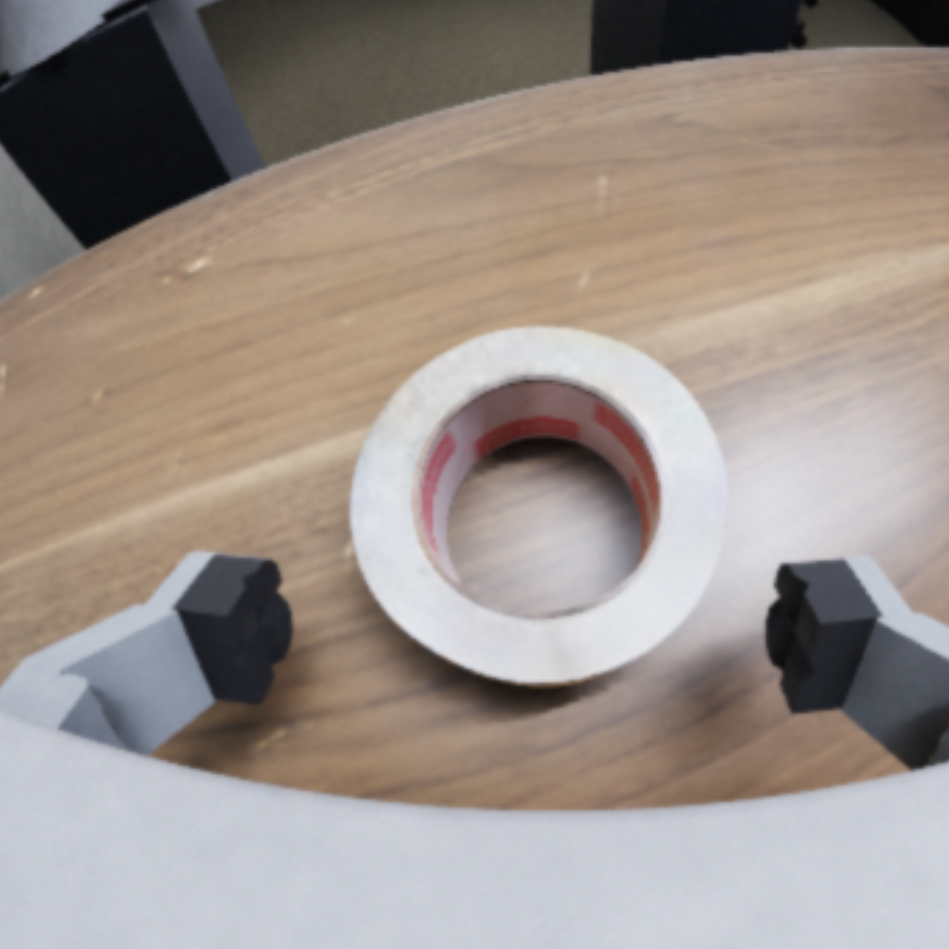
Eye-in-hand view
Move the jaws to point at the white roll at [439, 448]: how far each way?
0.017 meters left and 0.013 meters up
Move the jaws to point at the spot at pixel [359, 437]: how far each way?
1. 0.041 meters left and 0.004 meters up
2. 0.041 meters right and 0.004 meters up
1
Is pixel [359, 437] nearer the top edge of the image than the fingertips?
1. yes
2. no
1
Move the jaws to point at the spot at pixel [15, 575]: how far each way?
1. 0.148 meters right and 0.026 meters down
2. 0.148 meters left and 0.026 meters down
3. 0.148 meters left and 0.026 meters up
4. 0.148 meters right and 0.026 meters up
2
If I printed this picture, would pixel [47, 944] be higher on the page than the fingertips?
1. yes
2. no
2
